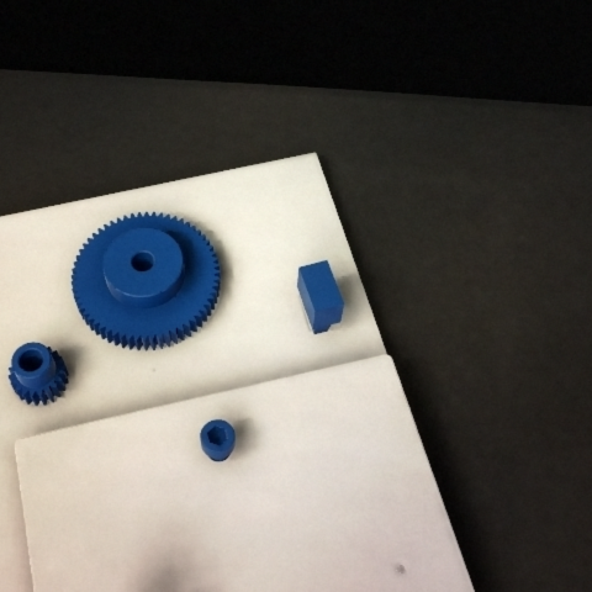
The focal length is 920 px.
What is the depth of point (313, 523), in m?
0.333
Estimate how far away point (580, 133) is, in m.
0.440
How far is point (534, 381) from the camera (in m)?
0.380
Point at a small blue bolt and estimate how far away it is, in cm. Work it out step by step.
Location: (221, 440)
Endpoints: (217, 419), (217, 460)
Size in pixels = 460 - 419 = 41 px
Actual size ≈ 1.5 cm
Distance from the camera = focal length × actual size / size in pixels = 920 × 1.5 / 41 = 33.7 cm
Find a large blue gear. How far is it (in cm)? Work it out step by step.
Location: (151, 300)
Endpoints: (71, 281), (220, 281)
Size in pixels = 220 - 71 = 149 px
Actual size ≈ 6.2 cm
Distance from the camera = focal length × actual size / size in pixels = 920 × 6.2 / 149 = 38.3 cm
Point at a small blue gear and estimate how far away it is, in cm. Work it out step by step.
Location: (28, 378)
Endpoints: (23, 344), (52, 402)
Size in pixels = √((52 - 23)² + (402 - 344)²) = 65 px
Actual size ≈ 2.7 cm
Distance from the camera = focal length × actual size / size in pixels = 920 × 2.7 / 65 = 38.2 cm
